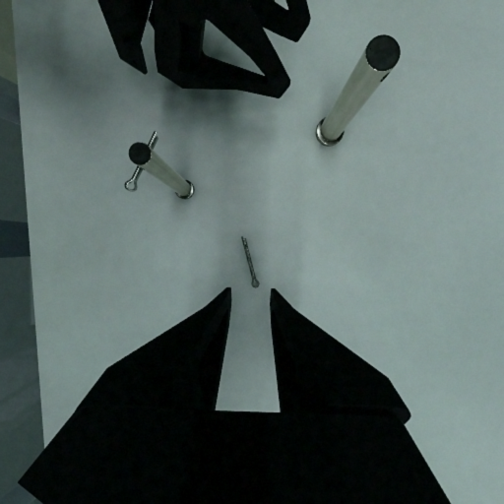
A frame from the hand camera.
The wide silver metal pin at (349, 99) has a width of 1.9 centimeters.
